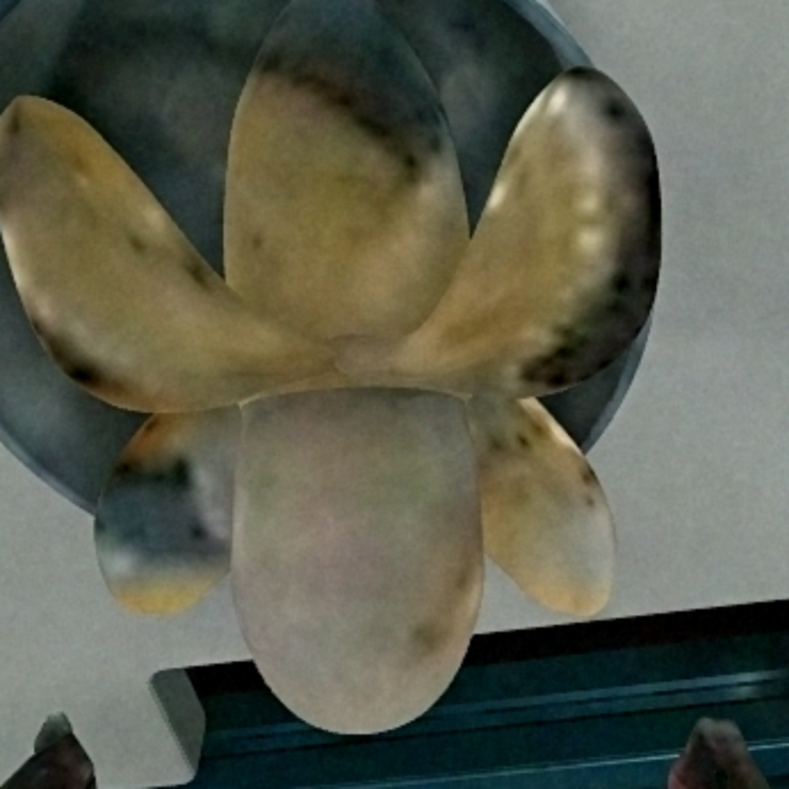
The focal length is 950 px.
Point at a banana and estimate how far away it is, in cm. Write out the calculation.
Location: (283, 397)
Edges: (276, 18), (465, 651)
Apparent span = √((465 - 276)² + (651 - 18)²) = 661 px
Actual span ≈ 10.1 cm
Depth = focal length × actual span / apparent span = 950 × 10.1 / 661 = 14.5 cm
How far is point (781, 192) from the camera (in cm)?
19.1
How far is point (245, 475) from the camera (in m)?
0.139
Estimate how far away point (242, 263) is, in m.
0.143
